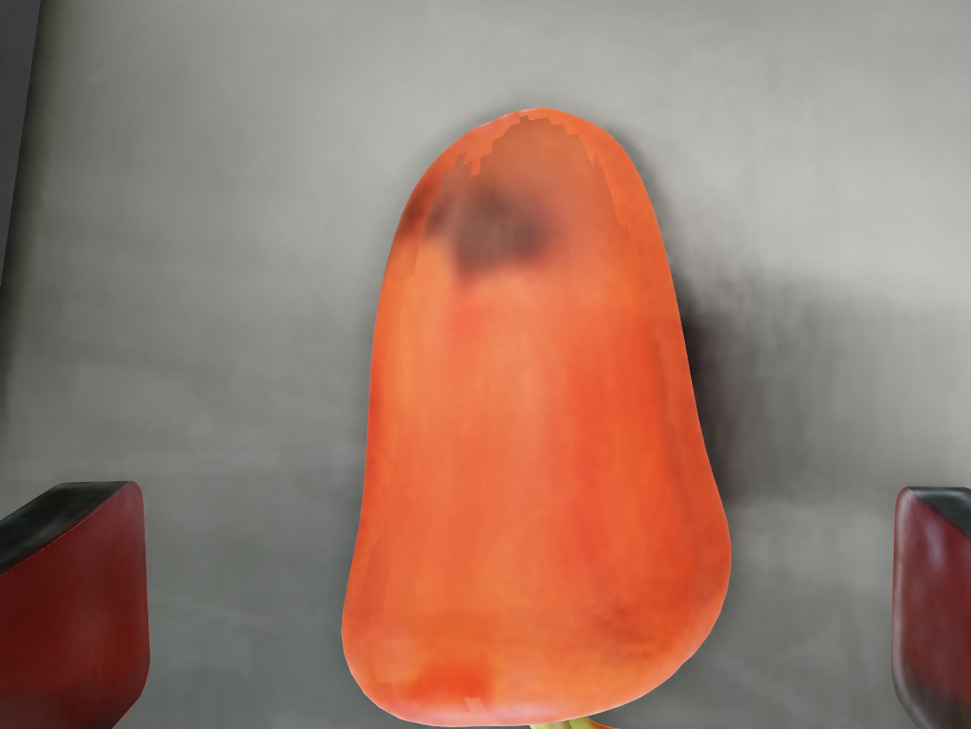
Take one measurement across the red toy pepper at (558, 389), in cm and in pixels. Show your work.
Physical span: about 7.2 cm
Edge pixels: (521, 725), (588, 120)
Span in pixels = sqrt((588 - 521)^2 + (725 - 120)^2) = 609 px
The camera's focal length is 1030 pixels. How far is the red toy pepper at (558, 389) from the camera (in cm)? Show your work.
Distance from the camera = focal length * physical span / span in pixels = 1030 * 7.2 / 609 = 12.2 cm
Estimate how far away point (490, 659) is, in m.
0.114
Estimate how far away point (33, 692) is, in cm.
8.2
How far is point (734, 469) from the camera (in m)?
0.157
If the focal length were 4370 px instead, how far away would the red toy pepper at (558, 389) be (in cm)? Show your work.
Distance from the camera = focal length * physical span / span in pixels = 4370 * 7.2 / 609 = 51.7 cm
